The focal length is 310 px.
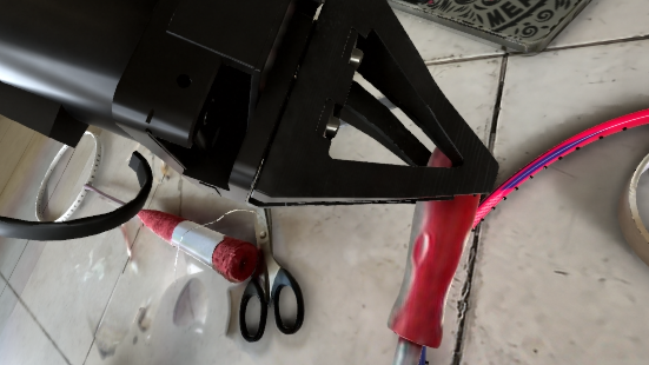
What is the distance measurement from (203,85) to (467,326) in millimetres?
207

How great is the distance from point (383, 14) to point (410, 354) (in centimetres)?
10.5

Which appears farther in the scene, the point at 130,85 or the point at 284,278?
the point at 284,278

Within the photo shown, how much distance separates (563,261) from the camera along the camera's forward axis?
18.6 cm

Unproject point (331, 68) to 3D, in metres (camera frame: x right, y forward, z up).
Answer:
(0.001, 0.078, 0.028)

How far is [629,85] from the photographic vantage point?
0.202m

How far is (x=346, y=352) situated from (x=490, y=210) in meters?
0.138

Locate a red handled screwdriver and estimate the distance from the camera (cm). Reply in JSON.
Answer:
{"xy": [417, 300], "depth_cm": 10.6}

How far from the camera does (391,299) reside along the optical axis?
8.78 inches

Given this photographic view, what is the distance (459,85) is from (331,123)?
214 millimetres

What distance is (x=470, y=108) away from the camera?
0.245m

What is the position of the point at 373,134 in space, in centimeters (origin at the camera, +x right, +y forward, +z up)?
(2.0, 13.4, 2.0)

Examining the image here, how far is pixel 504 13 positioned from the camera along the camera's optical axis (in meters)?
0.245

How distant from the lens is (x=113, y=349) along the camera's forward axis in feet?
1.144

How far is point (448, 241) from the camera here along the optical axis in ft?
0.355

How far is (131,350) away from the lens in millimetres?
334

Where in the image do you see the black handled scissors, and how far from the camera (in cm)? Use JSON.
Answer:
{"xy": [265, 274], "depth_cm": 27.7}

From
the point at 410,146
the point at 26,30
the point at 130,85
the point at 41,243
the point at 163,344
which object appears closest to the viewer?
the point at 130,85

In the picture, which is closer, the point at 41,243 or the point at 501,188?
the point at 501,188
